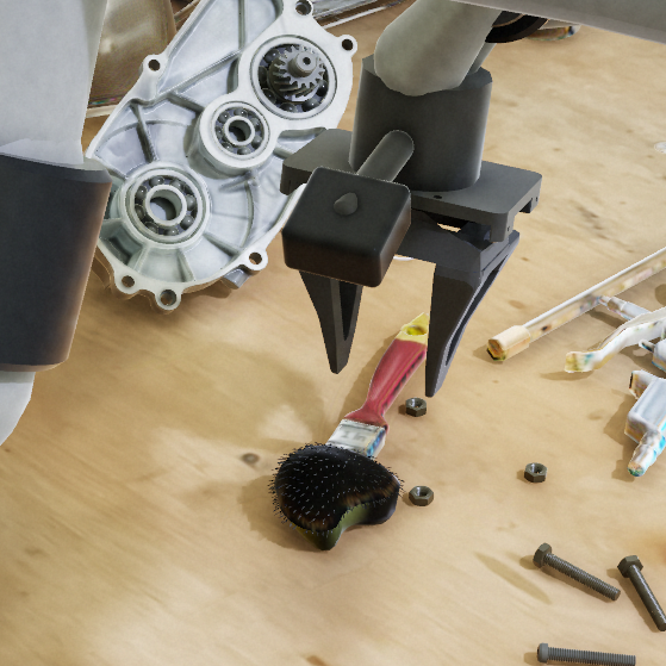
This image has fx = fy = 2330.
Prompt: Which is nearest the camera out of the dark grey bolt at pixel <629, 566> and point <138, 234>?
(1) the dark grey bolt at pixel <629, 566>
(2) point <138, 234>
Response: (1) the dark grey bolt at pixel <629, 566>

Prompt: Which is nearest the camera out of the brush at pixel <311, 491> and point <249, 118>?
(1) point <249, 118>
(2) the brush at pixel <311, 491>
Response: (2) the brush at pixel <311, 491>

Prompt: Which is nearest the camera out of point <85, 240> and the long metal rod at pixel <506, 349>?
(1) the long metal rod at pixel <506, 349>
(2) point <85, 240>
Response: (2) point <85, 240>

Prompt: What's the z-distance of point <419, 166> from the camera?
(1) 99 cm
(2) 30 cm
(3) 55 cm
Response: (1) 99 cm

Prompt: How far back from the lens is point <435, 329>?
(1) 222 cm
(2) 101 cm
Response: (2) 101 cm

